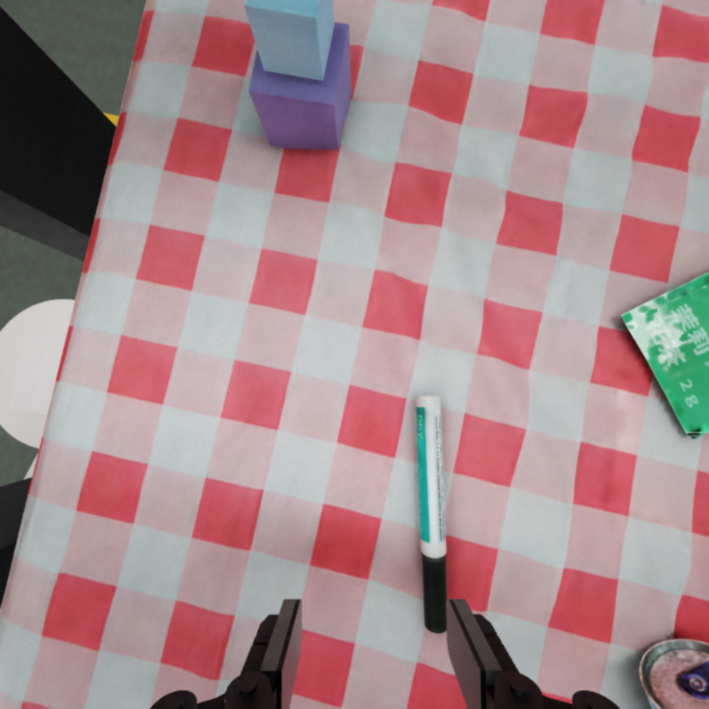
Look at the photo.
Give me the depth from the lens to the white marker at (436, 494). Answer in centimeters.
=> 21.8cm
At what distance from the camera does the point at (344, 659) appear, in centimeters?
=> 22.6cm
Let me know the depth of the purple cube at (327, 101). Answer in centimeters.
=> 20.1cm
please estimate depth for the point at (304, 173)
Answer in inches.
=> 9.7in
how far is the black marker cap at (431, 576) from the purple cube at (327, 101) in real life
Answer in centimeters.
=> 29.1cm
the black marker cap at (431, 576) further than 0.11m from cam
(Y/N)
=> Y
